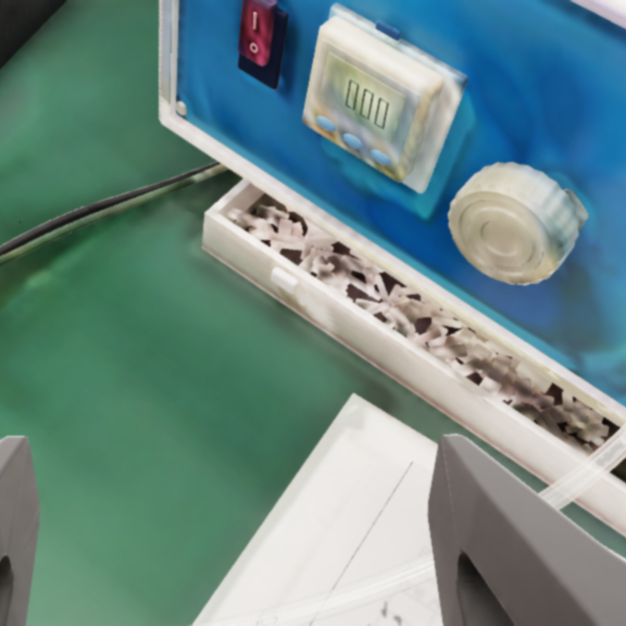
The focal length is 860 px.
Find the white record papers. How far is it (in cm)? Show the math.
Pixel: (329, 500)
Endpoints: (274, 506), (350, 559)
Size in pixels = √((350 − 274)² + (559 − 506)²) = 93 px
True size ≈ 2.5 cm
Distance = focal length × true size ÷ size in pixels = 860 × 2.5 ÷ 93 = 23.1 cm
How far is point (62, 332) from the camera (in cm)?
26.3
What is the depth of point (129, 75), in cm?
33.1
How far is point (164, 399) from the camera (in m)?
0.25
